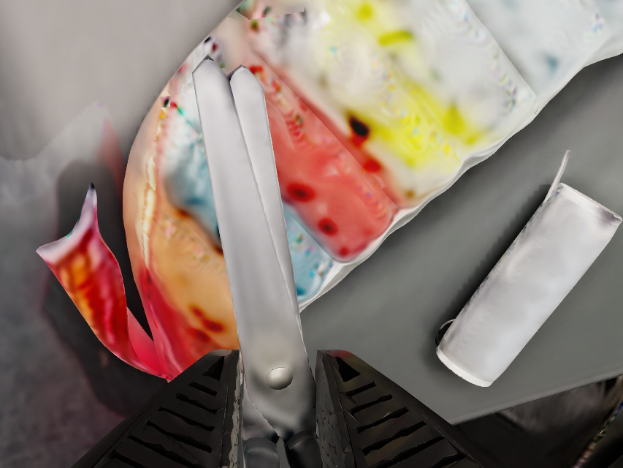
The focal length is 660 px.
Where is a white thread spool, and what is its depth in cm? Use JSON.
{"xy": [536, 250], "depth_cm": 16.5}
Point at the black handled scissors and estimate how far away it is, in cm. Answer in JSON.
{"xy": [271, 397], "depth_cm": 10.2}
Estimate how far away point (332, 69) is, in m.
0.133
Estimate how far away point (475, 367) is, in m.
0.176
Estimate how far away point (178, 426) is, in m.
0.082
